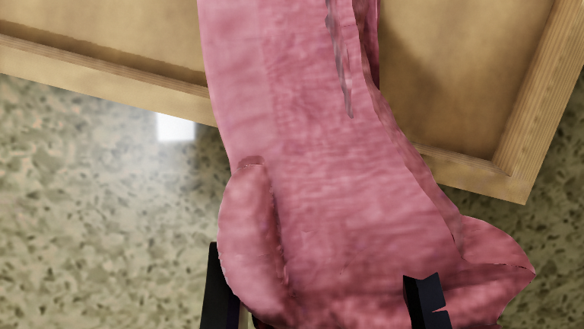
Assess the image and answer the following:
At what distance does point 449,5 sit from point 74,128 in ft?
0.44

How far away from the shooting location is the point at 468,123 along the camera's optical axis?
189mm

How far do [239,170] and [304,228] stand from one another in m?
0.02

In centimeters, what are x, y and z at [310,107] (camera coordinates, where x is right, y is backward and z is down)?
(0.4, -12.2, -1.3)

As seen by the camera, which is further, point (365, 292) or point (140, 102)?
point (140, 102)

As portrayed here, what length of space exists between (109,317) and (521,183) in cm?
15.9

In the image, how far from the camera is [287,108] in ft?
0.40

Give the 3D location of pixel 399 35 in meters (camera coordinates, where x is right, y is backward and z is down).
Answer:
(0.035, -0.180, -0.042)

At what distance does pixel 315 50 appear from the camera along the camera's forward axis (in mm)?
123

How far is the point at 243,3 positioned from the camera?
123mm

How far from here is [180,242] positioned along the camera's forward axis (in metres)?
0.21

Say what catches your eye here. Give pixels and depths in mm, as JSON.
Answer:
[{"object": "wooden tray wall", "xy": [533, 126], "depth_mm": 173}]

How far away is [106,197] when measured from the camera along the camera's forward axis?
20.0 centimetres

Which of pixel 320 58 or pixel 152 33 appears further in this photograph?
pixel 152 33

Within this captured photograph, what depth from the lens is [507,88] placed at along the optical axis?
7.33 inches

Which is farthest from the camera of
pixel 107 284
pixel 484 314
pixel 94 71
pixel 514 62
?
pixel 107 284

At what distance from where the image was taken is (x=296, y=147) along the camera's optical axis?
0.12 meters

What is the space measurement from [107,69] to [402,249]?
4.20 inches
